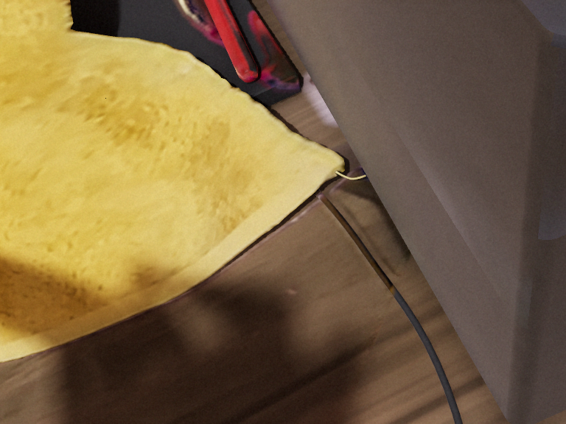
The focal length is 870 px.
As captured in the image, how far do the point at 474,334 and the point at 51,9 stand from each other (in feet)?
0.74

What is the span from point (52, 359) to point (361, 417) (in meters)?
0.13

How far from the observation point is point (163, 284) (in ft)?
1.17

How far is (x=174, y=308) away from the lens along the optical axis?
35.7 centimetres

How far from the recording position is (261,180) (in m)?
0.36

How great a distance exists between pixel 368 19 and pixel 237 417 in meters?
0.16

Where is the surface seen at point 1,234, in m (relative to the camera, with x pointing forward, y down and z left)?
(0.346, 0.009, 0.111)

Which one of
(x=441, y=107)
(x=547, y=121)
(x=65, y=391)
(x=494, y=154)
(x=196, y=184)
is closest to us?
(x=547, y=121)

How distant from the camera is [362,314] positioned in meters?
0.34

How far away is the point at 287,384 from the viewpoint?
329 mm

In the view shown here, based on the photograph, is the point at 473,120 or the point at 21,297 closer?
the point at 473,120

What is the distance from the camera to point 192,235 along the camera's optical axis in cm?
36.5

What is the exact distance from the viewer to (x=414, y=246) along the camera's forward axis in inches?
12.83

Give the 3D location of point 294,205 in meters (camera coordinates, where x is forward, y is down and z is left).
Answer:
(0.361, -0.003, -0.005)

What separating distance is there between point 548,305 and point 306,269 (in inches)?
5.79

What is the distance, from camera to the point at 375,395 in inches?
12.61

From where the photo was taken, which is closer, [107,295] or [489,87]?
[489,87]
